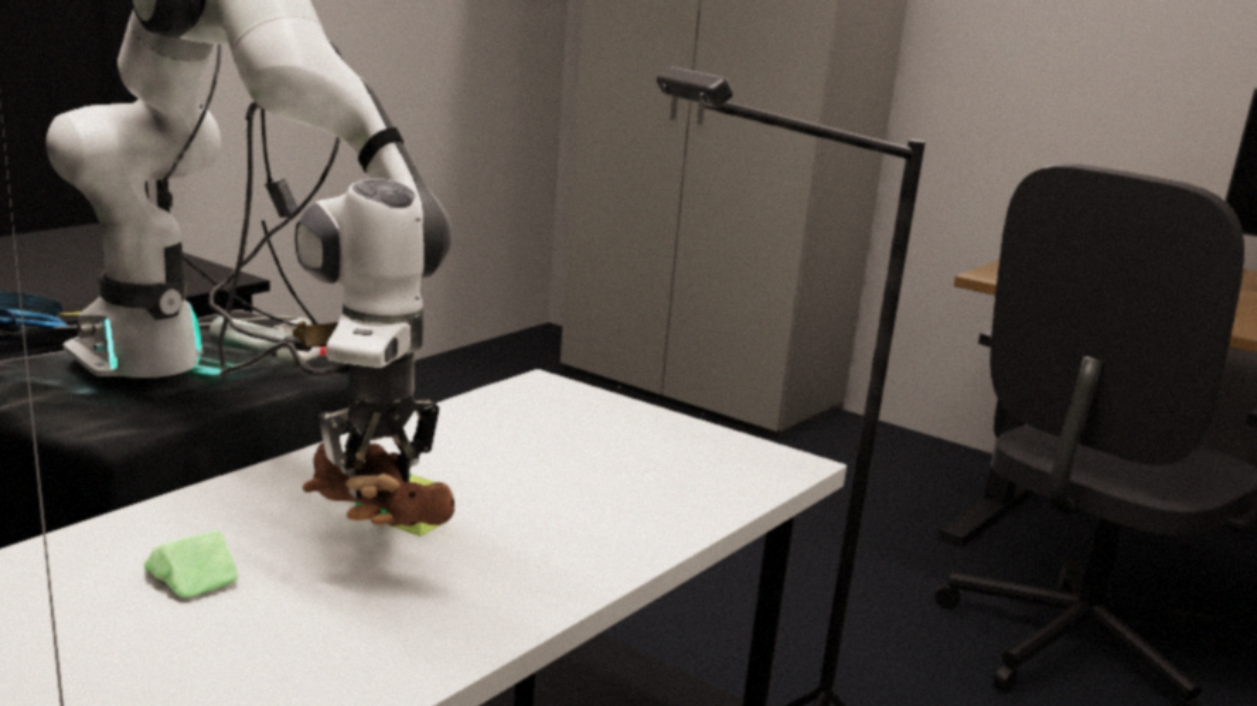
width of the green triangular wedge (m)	0.09
